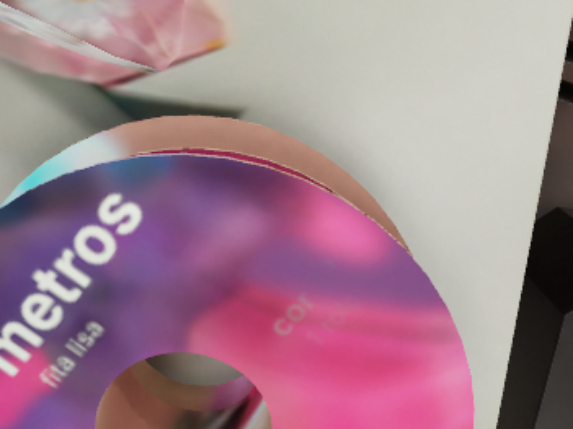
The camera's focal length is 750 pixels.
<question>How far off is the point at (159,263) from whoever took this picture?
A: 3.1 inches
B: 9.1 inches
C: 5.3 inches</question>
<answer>C</answer>
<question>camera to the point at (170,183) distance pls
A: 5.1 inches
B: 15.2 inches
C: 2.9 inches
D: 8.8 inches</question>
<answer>A</answer>
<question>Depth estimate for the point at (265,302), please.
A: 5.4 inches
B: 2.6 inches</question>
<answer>A</answer>
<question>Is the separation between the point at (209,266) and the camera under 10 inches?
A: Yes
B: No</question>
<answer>A</answer>
